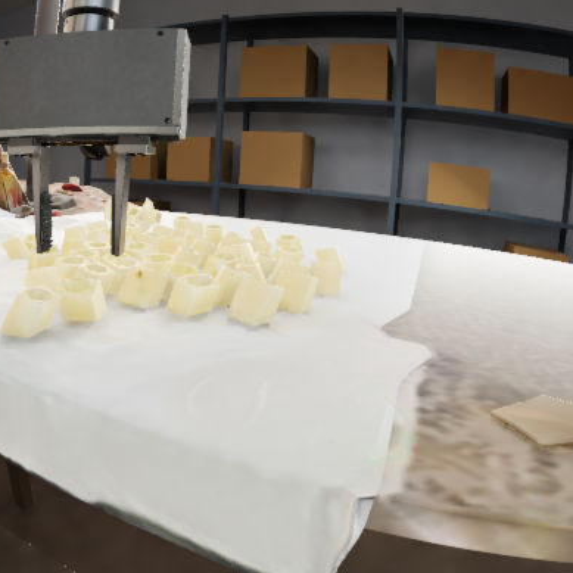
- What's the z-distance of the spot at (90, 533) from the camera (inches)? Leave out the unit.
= 36.2
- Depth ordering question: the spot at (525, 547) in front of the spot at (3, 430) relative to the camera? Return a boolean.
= True
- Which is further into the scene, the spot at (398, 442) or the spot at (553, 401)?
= spot at (553, 401)
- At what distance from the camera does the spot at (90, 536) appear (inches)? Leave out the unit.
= 35.9
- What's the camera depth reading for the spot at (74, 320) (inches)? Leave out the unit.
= 14.0
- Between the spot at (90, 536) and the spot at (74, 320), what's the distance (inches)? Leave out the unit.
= 33.2
